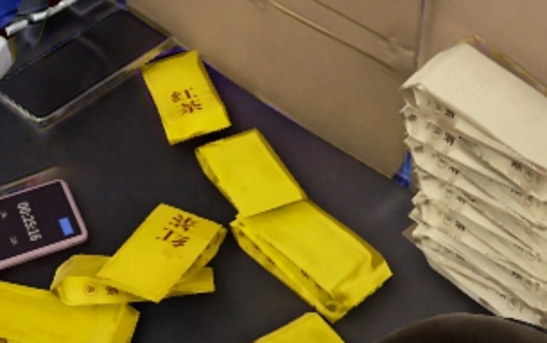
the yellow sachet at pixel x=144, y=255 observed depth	102.4 centimeters
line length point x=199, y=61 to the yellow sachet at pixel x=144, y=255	25.9 centimeters
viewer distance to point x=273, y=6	110.9 centimeters
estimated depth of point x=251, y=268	106.1 centimeters
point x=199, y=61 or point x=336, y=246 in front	Point x=336, y=246
